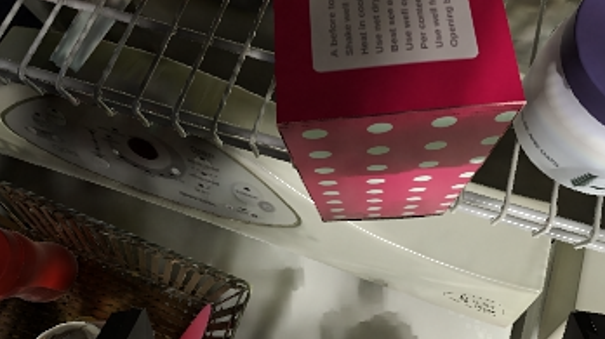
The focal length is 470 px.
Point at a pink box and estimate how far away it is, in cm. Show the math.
Location: (388, 58)
Edge pixels: (273, 11), (504, 2)
Size in pixels = sqrt((504 - 273)^2 + (11 - 2)^2) = 231 px
Actual size ≈ 6.6 cm
Depth = focal length * actual size / size in pixels = 470 * 6.6 / 231 = 13.4 cm
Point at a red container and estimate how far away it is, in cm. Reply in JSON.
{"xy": [59, 266], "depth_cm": 51.1}
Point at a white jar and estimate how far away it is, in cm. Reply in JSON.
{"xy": [595, 166], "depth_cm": 23.2}
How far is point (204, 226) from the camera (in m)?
0.57
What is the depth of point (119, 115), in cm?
47.3
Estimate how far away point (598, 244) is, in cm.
28.0
